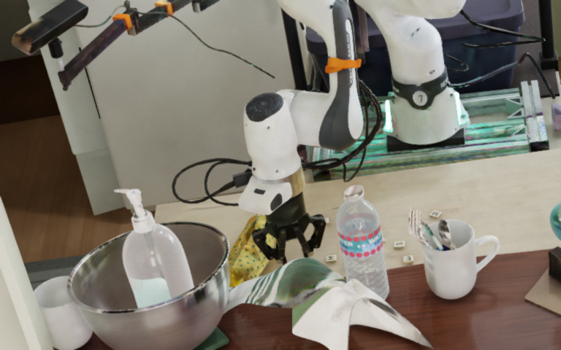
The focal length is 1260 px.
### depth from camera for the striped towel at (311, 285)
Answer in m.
1.87 m

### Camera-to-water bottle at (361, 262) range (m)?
1.93 m

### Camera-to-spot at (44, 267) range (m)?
4.17 m

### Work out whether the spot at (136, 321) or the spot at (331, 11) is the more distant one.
the spot at (331, 11)

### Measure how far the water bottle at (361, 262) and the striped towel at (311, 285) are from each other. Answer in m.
0.10 m

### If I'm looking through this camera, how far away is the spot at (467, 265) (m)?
1.92 m

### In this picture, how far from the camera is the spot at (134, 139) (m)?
4.12 m

